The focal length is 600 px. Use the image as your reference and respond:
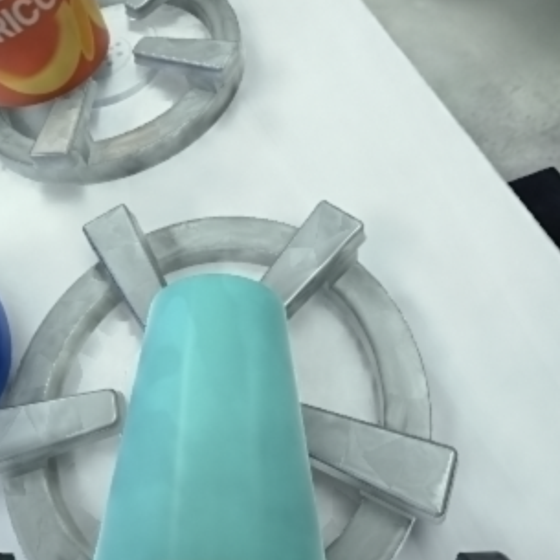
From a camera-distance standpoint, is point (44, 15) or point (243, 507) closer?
point (243, 507)

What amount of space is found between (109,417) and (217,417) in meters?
0.060

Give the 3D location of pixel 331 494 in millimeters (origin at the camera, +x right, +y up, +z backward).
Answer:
(14, -59, -178)

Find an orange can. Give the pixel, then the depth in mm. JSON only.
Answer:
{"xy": [13, 52], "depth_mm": 210}

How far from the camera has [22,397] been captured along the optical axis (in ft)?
0.632

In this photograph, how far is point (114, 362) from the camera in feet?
0.660

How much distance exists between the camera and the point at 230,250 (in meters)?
0.212

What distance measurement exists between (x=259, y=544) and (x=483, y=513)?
0.086m

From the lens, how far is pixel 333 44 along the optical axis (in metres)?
0.265

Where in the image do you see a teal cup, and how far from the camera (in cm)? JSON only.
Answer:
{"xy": [201, 500], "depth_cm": 11.6}

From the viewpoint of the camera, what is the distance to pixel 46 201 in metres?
0.244

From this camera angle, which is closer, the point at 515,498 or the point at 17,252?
the point at 515,498

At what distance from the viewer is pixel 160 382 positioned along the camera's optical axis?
5.31 inches

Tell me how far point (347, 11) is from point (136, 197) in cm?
13.4

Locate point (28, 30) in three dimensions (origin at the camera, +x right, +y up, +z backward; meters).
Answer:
(-0.092, 0.091, -0.206)

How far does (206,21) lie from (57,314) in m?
0.157

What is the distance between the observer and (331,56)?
10.32 inches

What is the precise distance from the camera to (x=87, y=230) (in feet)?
0.662

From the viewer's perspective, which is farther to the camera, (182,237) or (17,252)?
(17,252)
